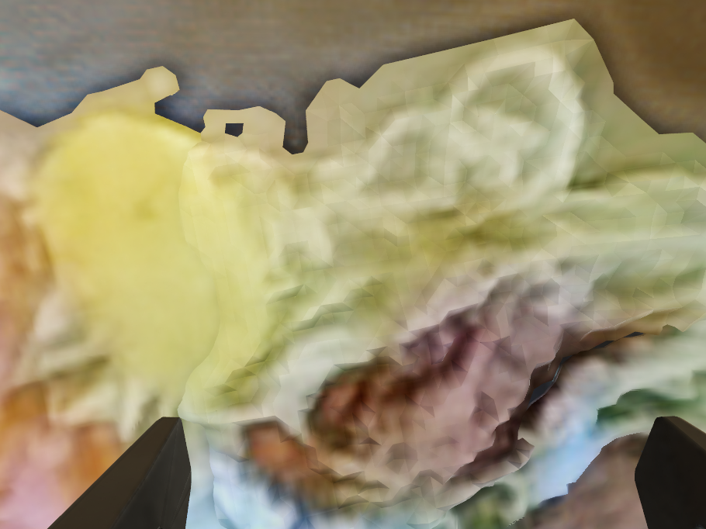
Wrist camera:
### how far behind the spot at pixel x=674, y=106, depth-wise, is the spot at pixel x=241, y=274, in cm?
2.4cm

### Please report the distance between the lens and the spot at pixel x=36, y=508. (in cm)
12.3cm

### Roughly how far is the spot at pixel x=334, y=395 from the spot at pixel x=36, y=508 in the actual scene, in cm?
6.5cm

